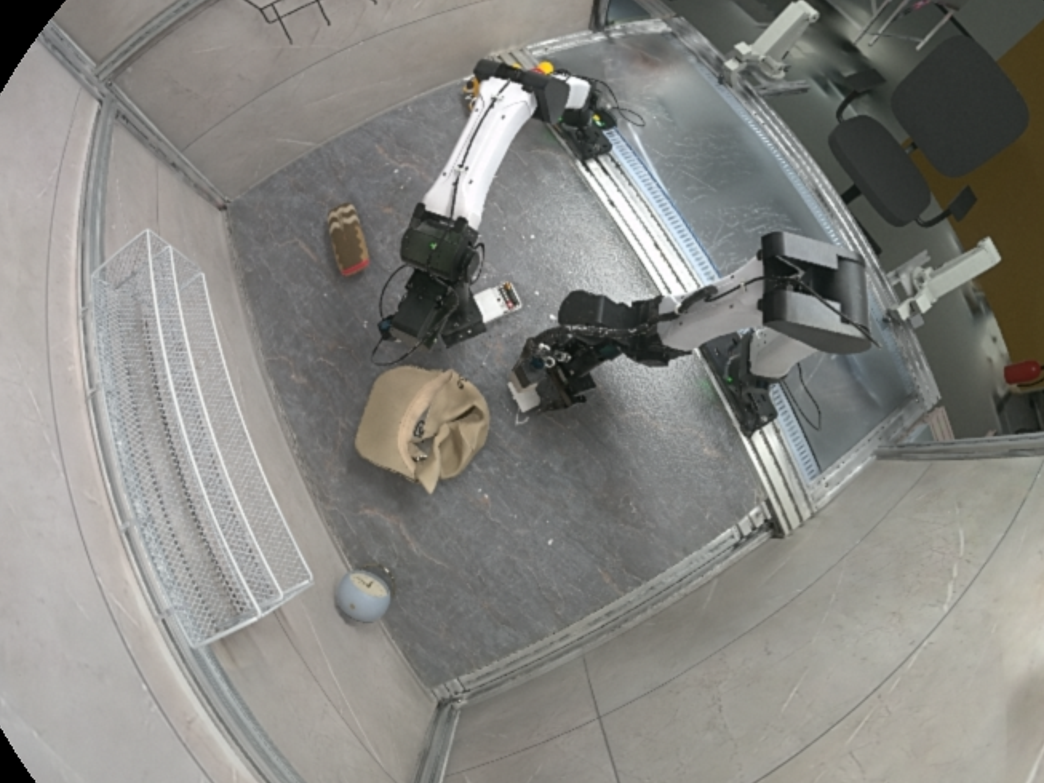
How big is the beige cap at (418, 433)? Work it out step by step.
Actual span ≈ 18.2 cm
Edges: (398, 472), (452, 370)
Span in pixels = √((452 - 398)² + (472 - 370)²) = 115 px
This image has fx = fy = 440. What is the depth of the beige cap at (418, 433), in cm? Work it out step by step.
Depth = focal length · actual span / span in pixels = 440 · 18.2 / 115 = 69.6 cm
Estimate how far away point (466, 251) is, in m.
0.46
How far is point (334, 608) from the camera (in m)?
0.60
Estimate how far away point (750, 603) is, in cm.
61.2
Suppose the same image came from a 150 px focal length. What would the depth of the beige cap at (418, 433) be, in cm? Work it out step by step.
Depth = focal length · actual span / span in pixels = 150 · 18.2 / 115 = 23.7 cm
